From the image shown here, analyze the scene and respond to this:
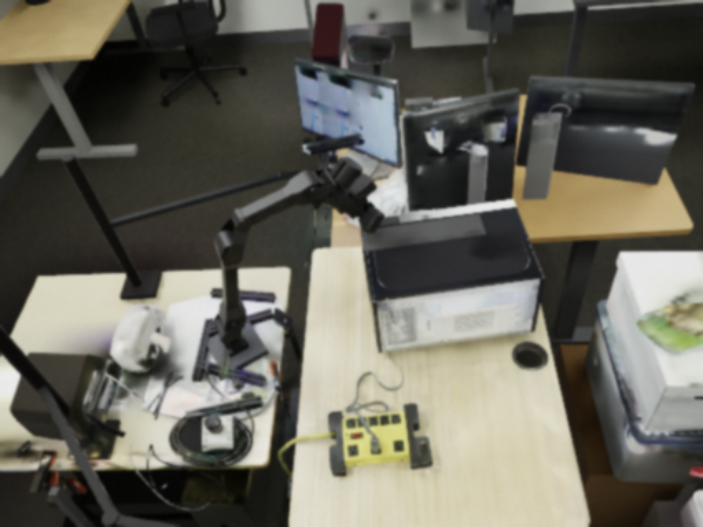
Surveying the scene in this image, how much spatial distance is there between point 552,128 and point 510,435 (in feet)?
3.246

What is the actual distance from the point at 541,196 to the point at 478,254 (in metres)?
0.695

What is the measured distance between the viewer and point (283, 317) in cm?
185.5

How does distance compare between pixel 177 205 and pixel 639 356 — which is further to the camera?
pixel 177 205

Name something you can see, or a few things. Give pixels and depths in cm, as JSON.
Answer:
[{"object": "white curved shell", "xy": [142, 339], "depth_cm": 171.8}, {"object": "large rectangular box", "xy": [496, 276], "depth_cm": 157.5}, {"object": "grey cable", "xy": [353, 404], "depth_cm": 148.2}, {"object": "emergency stop button", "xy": [212, 427], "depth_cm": 152.3}]

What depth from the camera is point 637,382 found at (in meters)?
1.621

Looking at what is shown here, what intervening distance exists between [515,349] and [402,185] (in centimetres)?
84.6

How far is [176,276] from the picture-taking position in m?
2.068

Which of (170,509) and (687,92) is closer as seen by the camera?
(687,92)

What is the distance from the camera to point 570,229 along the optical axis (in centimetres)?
209.4

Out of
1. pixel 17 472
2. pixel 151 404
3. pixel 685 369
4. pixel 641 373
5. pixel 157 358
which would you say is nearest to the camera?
pixel 685 369

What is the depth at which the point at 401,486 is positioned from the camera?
1.501 metres

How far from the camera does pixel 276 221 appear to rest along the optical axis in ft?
11.088

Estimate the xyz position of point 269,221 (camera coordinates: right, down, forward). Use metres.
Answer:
(-0.443, -0.227, 3.385)

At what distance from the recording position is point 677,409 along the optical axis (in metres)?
1.496

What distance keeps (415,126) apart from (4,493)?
7.009ft

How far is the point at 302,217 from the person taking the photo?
338.0 cm

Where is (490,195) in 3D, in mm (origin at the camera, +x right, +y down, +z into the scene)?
(482, -235, 2159)
